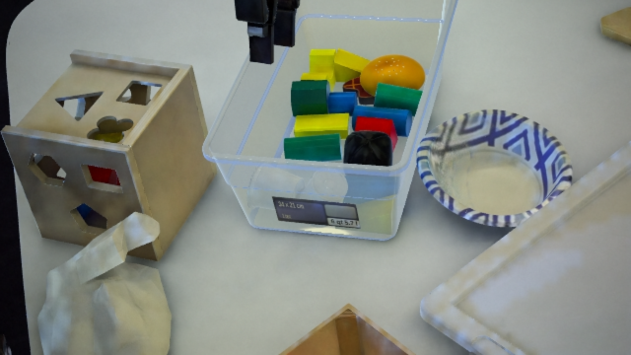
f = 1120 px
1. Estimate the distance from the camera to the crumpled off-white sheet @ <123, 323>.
Estimated at 100.5 cm.
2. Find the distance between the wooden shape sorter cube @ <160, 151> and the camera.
Close to 108.2 cm.
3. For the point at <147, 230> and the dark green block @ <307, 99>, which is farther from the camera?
That's the dark green block @ <307, 99>.
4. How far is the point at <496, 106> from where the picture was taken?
About 123.8 cm.
